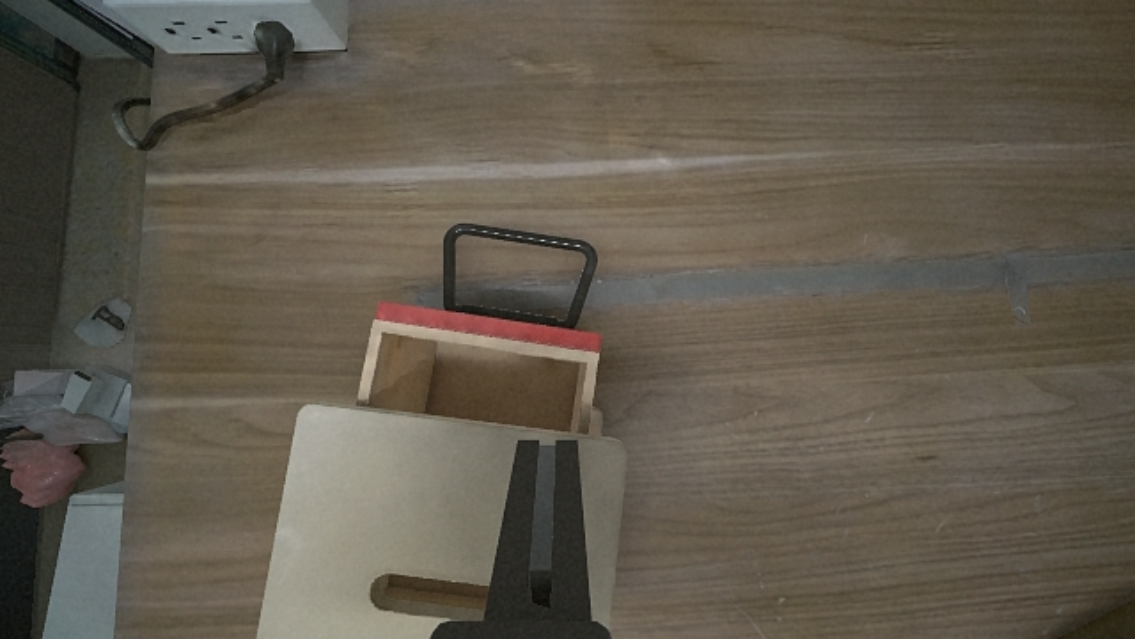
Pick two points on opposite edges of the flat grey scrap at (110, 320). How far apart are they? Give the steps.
Physical span ≈ 15.6 cm
Endpoints: (87, 344), (127, 304)
Span in the image = sqrt((127 - 87)^2 + (344 - 304)^2) = 57 px
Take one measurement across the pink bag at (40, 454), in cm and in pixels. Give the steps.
Physical span ≈ 20.8 cm
Endpoints: (28, 427), (60, 498)
Span in the image = sqrt((60 - 28)^2 + (498 - 427)^2) = 78 px
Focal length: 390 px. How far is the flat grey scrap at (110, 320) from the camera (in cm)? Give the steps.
Depth = focal length * physical span / span in the image = 390 * 15.6 / 57 = 106.7 cm
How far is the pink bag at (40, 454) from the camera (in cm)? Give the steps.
Depth = focal length * physical span / span in the image = 390 * 20.8 / 78 = 104.0 cm
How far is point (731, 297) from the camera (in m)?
0.294
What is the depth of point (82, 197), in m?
1.187
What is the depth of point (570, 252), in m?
0.297
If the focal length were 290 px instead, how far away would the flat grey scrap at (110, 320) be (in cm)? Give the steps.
Depth = focal length * physical span / span in the image = 290 * 15.6 / 57 = 79.4 cm
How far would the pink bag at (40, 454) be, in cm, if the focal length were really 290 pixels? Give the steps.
Depth = focal length * physical span / span in the image = 290 * 20.8 / 78 = 77.3 cm
